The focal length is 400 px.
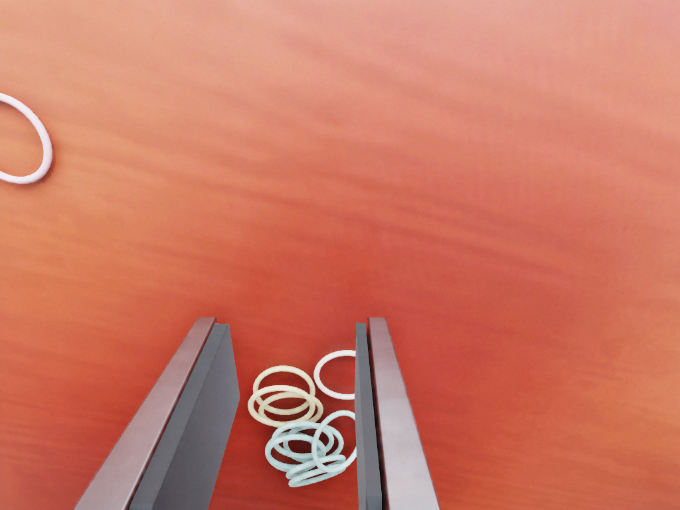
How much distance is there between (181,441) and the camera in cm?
6.2

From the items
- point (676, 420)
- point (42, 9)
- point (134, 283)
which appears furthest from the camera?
point (676, 420)

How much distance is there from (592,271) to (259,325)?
0.10m

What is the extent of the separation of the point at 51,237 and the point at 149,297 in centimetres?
2.9

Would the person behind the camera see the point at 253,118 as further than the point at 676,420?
No

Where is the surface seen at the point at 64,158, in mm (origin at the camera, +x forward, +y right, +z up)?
(97, -66, 23)

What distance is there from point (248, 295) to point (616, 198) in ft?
0.33

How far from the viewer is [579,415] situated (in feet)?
0.45

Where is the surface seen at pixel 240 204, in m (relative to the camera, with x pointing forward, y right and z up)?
(0.102, -0.025, 0.013)

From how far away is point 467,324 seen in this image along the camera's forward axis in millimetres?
119

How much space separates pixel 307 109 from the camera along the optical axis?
91 mm

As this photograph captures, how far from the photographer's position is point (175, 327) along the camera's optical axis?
11.9 centimetres

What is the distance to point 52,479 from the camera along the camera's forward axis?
15.2cm

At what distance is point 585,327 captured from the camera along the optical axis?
0.391 feet

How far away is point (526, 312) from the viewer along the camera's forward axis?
11.7 centimetres

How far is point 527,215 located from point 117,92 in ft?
0.34

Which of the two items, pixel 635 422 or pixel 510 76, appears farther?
pixel 635 422
